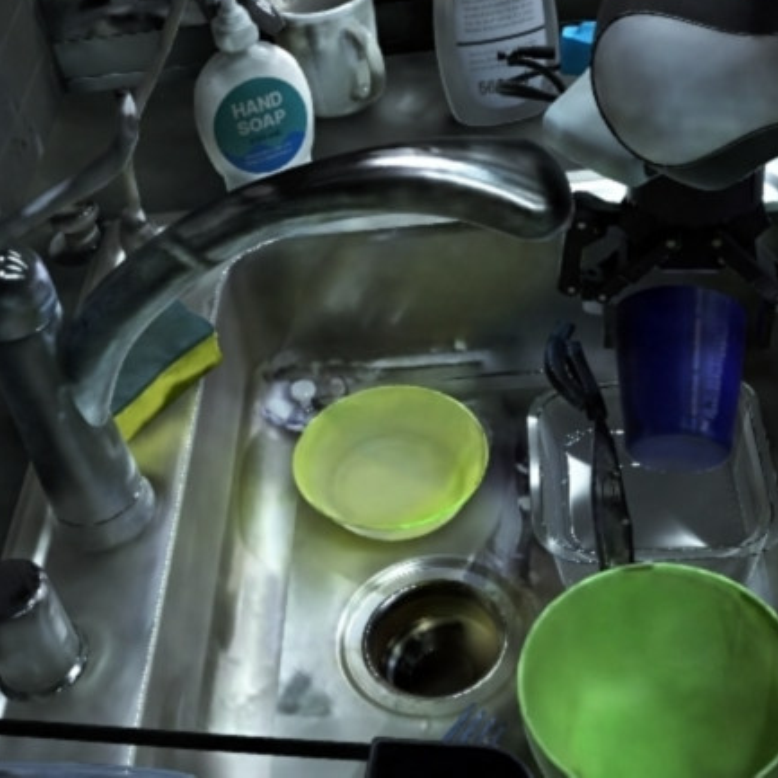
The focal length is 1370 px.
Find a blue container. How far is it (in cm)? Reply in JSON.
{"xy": [674, 351], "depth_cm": 80.6}
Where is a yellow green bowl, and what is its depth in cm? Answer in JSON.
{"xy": [387, 491], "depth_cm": 90.7}
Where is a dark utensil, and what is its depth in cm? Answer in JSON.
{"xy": [590, 399], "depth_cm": 85.4}
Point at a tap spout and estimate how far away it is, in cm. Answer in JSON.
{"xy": [505, 200], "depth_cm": 60.8}
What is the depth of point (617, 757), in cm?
74.1
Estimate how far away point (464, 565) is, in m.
0.868
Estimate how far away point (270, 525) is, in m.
0.903
